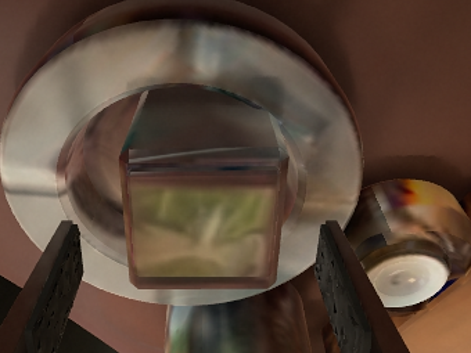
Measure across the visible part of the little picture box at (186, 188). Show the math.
Actual size ~ 5.8 cm
Endpoints: (120, 188), (285, 188)
Size in the image = 285 - 120 = 165 px
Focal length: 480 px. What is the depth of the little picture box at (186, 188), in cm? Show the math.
Distance = focal length * actual size / size in the image = 480 * 5.8 / 165 = 16.9 cm
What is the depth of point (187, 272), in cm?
18.4
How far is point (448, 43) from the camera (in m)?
0.21
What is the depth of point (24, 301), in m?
0.14
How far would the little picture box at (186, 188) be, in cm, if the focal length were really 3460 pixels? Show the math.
Distance = focal length * actual size / size in the image = 3460 * 5.8 / 165 = 121.6 cm
